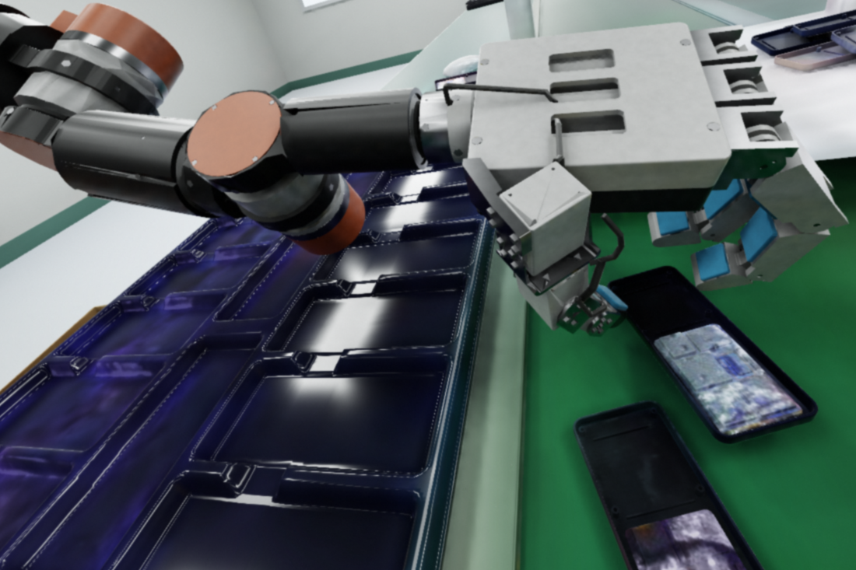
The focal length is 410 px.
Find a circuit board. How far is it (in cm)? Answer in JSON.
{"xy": [707, 374], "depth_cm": 23.0}
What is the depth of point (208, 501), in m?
0.228
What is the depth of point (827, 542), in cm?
17.7
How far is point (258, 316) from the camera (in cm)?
36.1
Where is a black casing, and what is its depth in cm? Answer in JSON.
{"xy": [662, 293], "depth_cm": 29.0}
